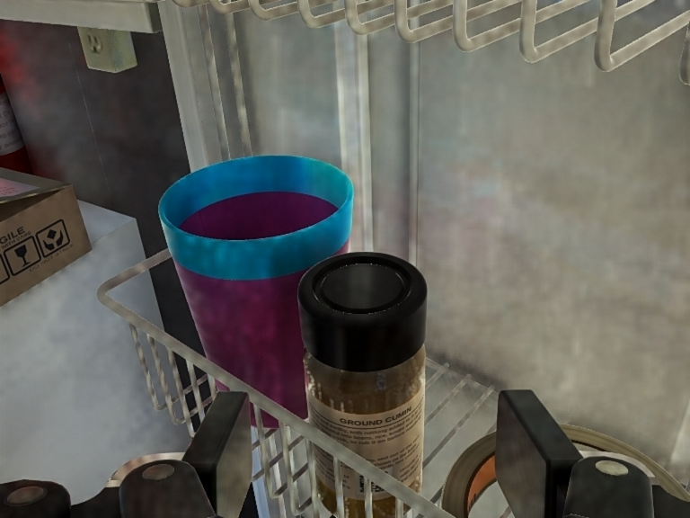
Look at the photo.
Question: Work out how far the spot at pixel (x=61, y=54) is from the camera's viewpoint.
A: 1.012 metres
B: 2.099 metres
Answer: A

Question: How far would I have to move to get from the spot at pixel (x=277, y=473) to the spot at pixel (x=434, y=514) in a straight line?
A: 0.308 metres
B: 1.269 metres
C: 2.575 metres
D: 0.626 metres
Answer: A

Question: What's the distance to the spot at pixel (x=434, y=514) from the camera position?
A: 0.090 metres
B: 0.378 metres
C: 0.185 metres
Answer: C

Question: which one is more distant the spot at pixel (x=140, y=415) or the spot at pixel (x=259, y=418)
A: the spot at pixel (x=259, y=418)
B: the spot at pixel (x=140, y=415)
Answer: B

